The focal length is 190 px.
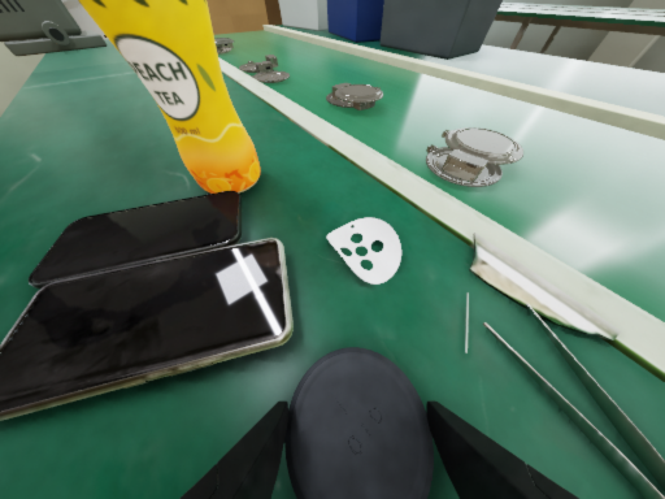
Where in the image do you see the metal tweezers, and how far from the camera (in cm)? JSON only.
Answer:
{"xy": [638, 439], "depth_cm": 9.0}

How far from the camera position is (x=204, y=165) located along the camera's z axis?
0.170 meters

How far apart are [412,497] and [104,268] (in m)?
0.222

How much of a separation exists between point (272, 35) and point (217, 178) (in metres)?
1.220

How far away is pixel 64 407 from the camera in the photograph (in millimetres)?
103

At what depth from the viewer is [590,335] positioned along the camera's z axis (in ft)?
0.405

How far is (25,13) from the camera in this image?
22.64 inches

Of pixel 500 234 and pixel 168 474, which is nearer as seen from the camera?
pixel 168 474

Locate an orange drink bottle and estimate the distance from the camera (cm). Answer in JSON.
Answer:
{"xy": [153, 30], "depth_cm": 10.9}

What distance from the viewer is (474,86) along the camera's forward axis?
0.456 m

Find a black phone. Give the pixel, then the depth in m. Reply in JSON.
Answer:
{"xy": [94, 330], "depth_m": 0.115}

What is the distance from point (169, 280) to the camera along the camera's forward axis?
133mm

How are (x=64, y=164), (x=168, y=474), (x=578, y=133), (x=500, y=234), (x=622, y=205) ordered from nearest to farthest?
(x=168, y=474) → (x=500, y=234) → (x=622, y=205) → (x=64, y=164) → (x=578, y=133)

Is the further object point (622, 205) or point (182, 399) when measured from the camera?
point (622, 205)

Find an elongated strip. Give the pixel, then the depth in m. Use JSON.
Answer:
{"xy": [487, 270], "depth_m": 0.146}

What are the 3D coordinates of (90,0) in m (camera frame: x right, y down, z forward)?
(-0.124, -0.127, 0.099)

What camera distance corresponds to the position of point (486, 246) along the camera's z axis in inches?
6.14

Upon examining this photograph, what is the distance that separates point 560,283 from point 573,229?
105 millimetres

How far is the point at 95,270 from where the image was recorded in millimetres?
140

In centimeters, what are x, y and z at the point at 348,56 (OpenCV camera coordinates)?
(5.5, -65.5, 65.8)

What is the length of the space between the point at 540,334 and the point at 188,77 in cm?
28.6

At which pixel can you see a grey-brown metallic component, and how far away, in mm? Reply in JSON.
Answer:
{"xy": [476, 151], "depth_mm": 230}
